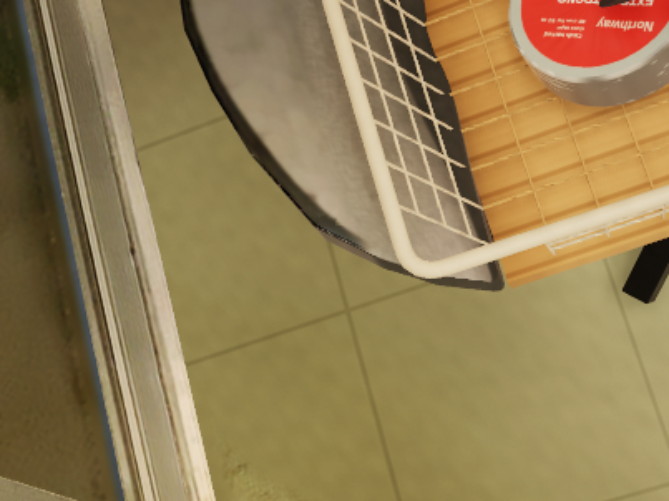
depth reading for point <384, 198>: 40.5 inches
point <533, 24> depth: 45.9 inches
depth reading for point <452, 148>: 47.0 inches
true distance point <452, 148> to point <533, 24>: 4.7 inches
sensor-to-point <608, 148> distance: 46.5 inches
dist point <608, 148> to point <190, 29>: 13.9 inches
